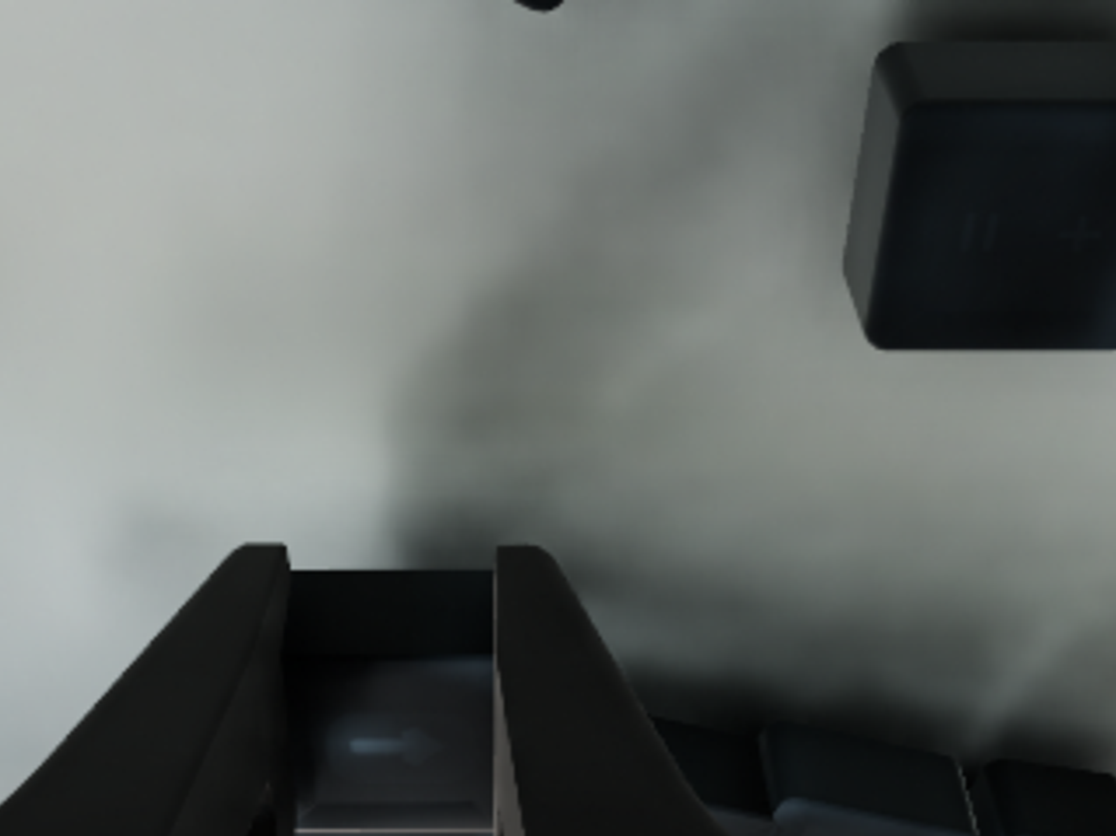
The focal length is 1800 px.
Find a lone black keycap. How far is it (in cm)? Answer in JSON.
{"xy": [981, 152], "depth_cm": 9.5}
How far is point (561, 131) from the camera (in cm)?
10.4
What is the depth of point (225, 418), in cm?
11.7
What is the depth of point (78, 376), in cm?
11.5
